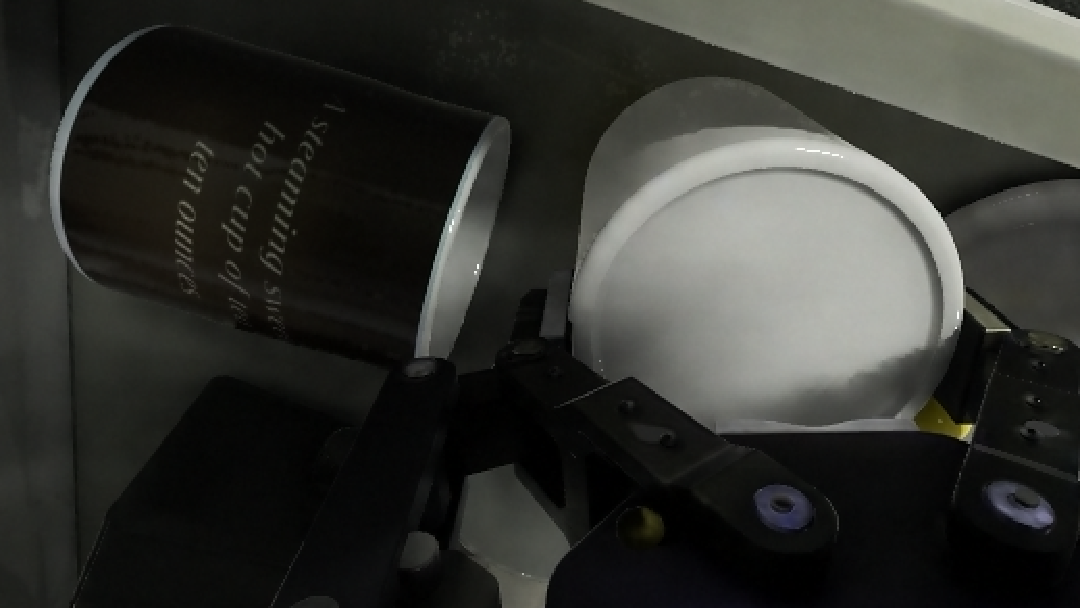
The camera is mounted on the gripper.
1. Is the breadth of the dark brown cylinder smaller than 40 millimetres? (Y/N)
N
2. camera to the dark brown cylinder distance pls
In mm, please. Don't use digits.
one hundred fifty-eight millimetres
